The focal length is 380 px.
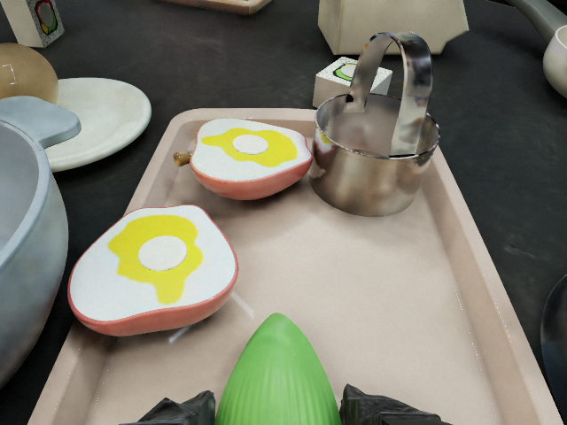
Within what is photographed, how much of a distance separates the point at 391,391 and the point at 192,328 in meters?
0.070

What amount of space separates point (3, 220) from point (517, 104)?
31.5cm

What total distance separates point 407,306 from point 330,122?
101 millimetres

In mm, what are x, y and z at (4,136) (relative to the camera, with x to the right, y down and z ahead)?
(-102, -28, 134)

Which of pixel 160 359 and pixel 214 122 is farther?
pixel 214 122

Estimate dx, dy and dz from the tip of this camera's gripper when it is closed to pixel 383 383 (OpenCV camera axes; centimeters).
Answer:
(3.4, 0.5, 2.0)

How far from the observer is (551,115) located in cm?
26.1

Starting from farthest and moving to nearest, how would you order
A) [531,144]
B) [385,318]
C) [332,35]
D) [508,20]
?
1. [508,20]
2. [332,35]
3. [531,144]
4. [385,318]

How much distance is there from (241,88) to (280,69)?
1.69 inches

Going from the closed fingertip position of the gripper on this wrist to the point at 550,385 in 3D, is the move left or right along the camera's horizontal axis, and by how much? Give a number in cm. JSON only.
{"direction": "right", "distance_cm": 9.1}

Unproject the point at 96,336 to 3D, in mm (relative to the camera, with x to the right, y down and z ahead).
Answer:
(-62, 41, 122)

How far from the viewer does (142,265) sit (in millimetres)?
123

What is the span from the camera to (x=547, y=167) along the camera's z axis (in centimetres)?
21.8

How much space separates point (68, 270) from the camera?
0.151 meters

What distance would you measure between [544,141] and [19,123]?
27.6cm

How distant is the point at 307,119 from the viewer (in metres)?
0.219

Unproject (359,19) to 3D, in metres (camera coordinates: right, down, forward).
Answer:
(0.056, -0.145, 0.284)

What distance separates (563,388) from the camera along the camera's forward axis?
0.411ft

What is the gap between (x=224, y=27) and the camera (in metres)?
0.351

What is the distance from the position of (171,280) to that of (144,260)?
0.012 m

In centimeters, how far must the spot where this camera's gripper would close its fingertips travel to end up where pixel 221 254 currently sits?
4.9

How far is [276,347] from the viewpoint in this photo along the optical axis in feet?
0.350

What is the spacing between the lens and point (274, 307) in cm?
14.2

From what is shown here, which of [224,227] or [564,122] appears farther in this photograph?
[564,122]

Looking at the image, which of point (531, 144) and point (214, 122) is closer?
point (214, 122)

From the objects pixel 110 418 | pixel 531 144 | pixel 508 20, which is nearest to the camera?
pixel 110 418
